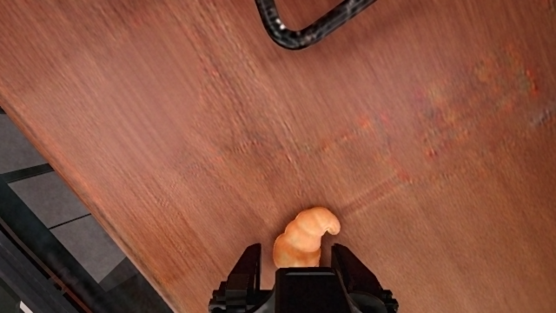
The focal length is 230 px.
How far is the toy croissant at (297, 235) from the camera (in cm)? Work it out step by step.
Physical size: about 3.0 cm
Edge pixels: (285, 228), (320, 248)
Apparent size = sqrt((320 - 285)^2 + (248 - 228)^2) = 40 px
Depth = focal length * physical size / apparent size = 230 * 3.0 / 40 = 17.2 cm
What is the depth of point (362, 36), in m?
0.153
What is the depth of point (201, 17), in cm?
15.2
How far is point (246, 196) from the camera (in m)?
0.176
